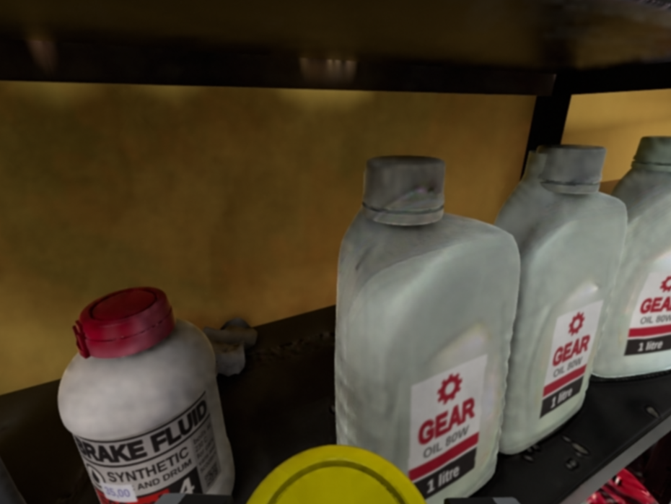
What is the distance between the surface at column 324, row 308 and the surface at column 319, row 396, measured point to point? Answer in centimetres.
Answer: 15.3 cm
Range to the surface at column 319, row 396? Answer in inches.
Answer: 12.4 in
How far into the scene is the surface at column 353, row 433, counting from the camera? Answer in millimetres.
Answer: 187 mm
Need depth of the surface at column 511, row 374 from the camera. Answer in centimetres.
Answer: 23.3 cm
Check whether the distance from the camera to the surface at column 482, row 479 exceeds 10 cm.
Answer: yes
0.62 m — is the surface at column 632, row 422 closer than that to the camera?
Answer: yes
